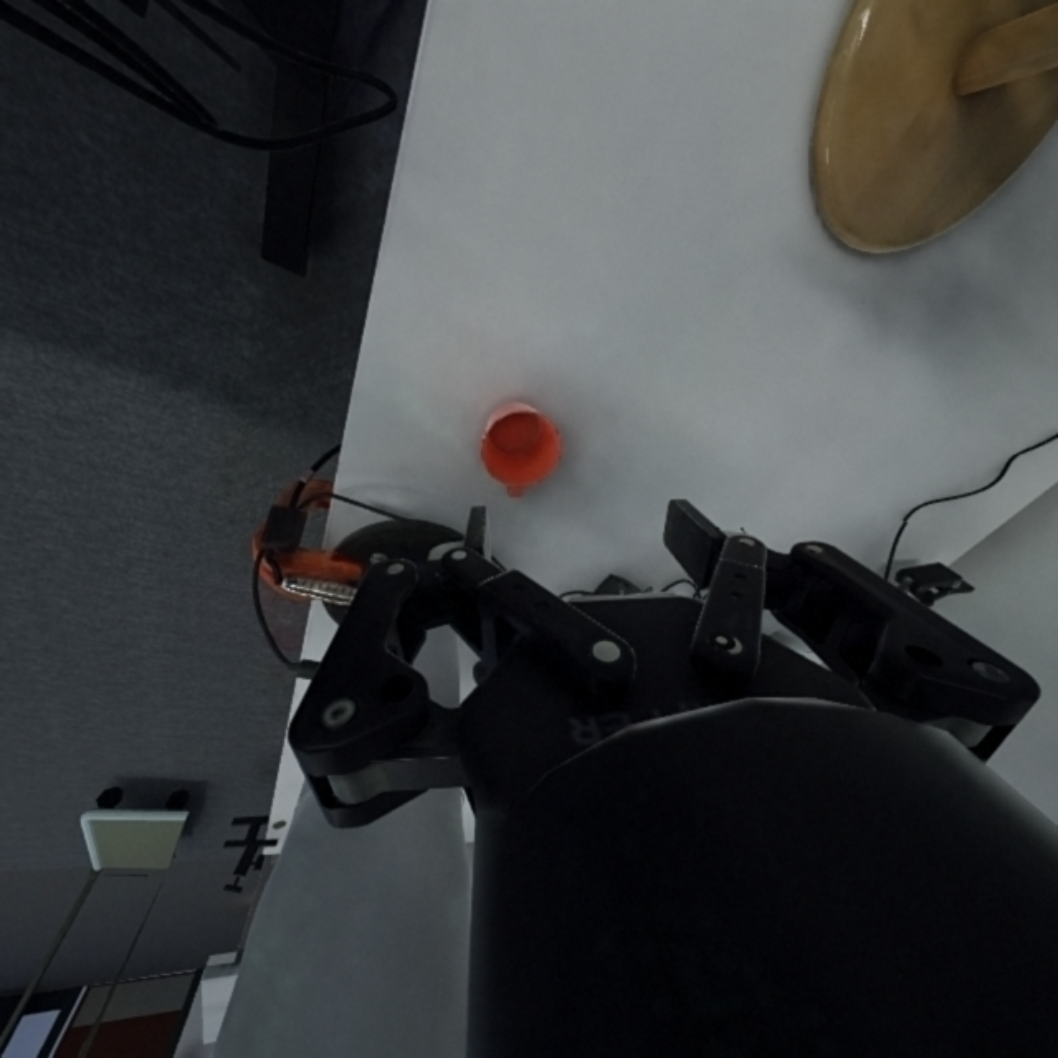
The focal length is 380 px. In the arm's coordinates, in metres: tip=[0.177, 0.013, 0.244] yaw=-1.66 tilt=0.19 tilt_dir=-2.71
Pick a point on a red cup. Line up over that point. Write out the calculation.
Red cup: at (534, 452)
Where the gripper would land: (522, 406)
Error right in the image ≈ 0.009 m
Error up in the image ≈ -0.035 m
Image right, in the arm's axes = (cos(yaw), sin(yaw)) = (cos(-1.66), sin(-1.66)) = (-0.089, -0.996)
Image up, in the arm's axes = (-sin(yaw), cos(yaw)) = (0.996, -0.089)
Move = error right × image right + error up × image up = 0.009 × (-0.089, -0.996) + (-0.035) × (0.996, -0.089) = (-0.036, -0.006) m
Goal = tip + move = (0.177, 0.013) + (-0.036, -0.006) = (0.141, 0.007) m
Distance to move = √((-0.036)² + (-0.006)²) = 0.036 m
Lined up already (within 0.02 m)? 0.036 ≥ 0.02, so no
